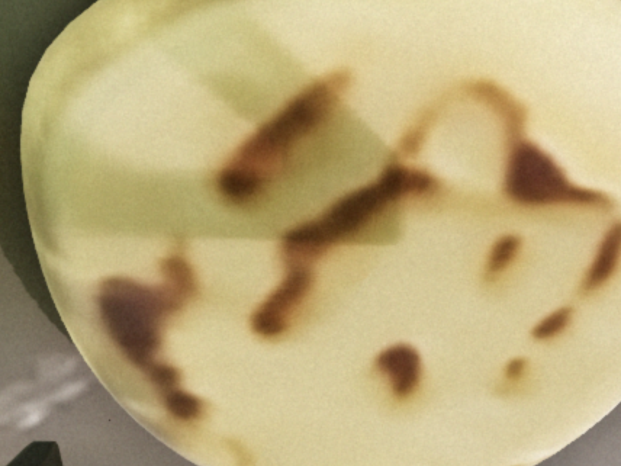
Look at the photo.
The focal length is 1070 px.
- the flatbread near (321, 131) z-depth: 14.5 cm
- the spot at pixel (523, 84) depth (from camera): 14.0 cm
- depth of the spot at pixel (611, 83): 14.1 cm
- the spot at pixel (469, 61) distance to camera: 13.9 cm
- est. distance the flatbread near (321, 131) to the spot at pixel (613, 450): 10.2 cm
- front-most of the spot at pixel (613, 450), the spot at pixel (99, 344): the spot at pixel (99, 344)
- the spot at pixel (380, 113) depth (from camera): 14.3 cm
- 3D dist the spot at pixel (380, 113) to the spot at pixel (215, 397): 5.8 cm
